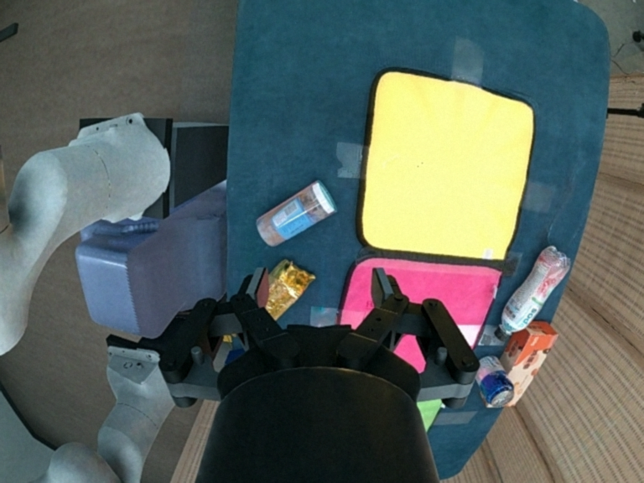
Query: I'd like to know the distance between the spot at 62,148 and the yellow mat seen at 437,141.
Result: around 20.3 inches
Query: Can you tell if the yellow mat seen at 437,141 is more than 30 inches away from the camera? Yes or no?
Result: no
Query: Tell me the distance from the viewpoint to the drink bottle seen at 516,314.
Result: around 19.3 inches
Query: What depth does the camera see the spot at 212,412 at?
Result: around 53.2 inches
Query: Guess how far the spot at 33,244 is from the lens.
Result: around 8.4 inches
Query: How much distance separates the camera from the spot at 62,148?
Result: around 10.6 inches
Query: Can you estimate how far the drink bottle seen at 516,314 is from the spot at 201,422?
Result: around 57.2 inches
